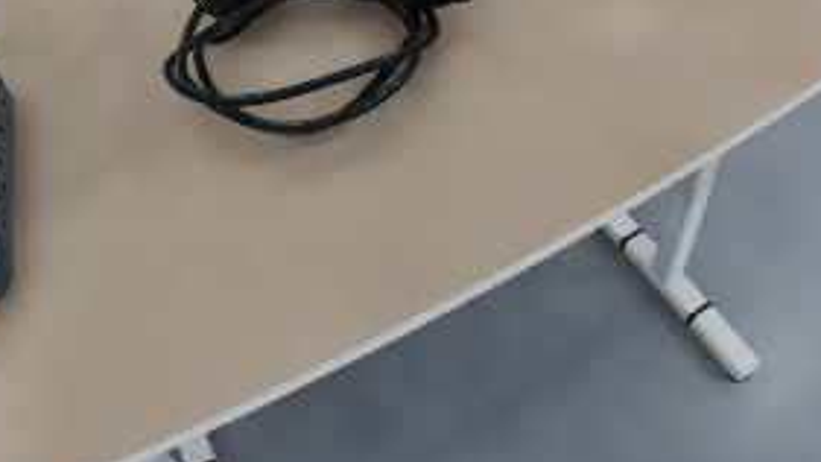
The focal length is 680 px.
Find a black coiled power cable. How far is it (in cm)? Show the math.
Location: (220, 1)
Opposite edges: (178, 48), (423, 51)
Apparent span = √((423 - 178)² + (51 - 48)²) = 245 px
Real span ≈ 13.7 cm
Distance = focal length × real span / apparent span = 680 × 13.7 / 245 = 38.0 cm
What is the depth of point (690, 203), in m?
0.990
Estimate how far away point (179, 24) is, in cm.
46.5
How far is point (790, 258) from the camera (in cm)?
117.9
